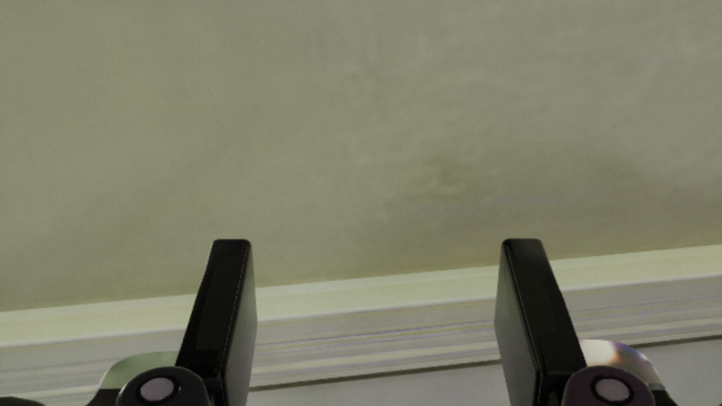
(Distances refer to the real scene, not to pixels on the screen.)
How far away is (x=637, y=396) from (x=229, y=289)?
6.6 cm

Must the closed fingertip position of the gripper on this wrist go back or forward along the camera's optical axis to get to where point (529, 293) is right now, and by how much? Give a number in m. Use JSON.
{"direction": "back", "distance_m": 0.023}

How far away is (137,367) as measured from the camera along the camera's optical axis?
11.6 cm

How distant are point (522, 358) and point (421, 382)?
0.840 feet

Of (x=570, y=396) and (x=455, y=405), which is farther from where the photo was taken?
(x=455, y=405)

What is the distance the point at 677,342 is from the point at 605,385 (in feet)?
1.010

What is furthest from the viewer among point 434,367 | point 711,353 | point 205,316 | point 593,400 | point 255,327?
point 711,353

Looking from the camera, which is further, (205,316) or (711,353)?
(711,353)

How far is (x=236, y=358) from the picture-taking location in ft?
0.400

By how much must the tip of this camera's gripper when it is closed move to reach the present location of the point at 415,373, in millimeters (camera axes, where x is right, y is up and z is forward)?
(23, -67, 213)

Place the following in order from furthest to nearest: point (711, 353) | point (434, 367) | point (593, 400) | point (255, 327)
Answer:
point (711, 353)
point (434, 367)
point (255, 327)
point (593, 400)

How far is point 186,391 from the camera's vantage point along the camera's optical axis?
0.337 ft

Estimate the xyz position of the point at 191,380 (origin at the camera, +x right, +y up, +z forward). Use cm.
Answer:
(-2.3, -2.4, 10.5)

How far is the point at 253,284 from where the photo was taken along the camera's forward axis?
0.475 feet

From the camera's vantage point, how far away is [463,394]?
1.256 feet

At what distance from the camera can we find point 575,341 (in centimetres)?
11.7

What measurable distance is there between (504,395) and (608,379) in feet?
0.975

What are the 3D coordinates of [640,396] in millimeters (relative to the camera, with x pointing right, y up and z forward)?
(37, -26, 102)

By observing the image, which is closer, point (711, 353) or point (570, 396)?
point (570, 396)

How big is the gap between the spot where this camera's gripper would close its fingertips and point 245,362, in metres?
0.033

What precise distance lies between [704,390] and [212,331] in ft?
1.232

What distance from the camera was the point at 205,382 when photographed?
0.111 meters

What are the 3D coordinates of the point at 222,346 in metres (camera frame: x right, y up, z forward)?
(-0.021, -0.022, 0.115)

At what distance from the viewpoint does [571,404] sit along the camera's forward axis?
101 mm

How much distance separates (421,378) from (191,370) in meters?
0.269

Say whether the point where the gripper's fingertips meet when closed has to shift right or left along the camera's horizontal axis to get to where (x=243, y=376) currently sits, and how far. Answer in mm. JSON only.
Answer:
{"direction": "left", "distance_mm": 23}

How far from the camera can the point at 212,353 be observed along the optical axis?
0.114 meters
